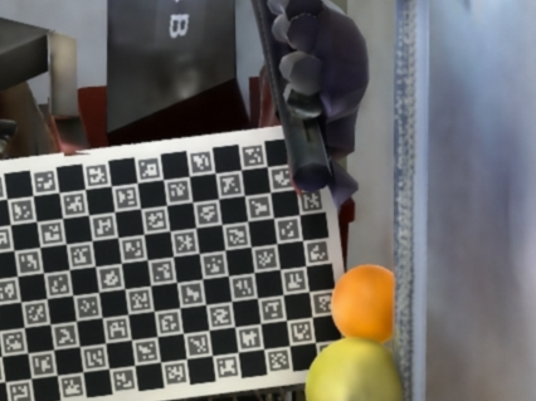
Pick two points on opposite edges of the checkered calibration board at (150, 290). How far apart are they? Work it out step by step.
Physical size ≈ 20.2 cm
Edges: (132, 144), (164, 400)
Size in pixels = sqrt((164 - 132)^2 + (400 - 144)^2) = 258 px
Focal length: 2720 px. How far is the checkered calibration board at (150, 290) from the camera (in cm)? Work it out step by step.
Depth = focal length * physical size / size in pixels = 2720 * 20.2 / 258 = 213.0 cm
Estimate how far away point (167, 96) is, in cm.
222.3
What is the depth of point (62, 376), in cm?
212.4
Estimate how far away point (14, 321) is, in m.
2.118
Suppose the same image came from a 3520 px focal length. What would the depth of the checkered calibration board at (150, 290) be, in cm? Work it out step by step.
Depth = focal length * physical size / size in pixels = 3520 * 20.2 / 258 = 275.6 cm
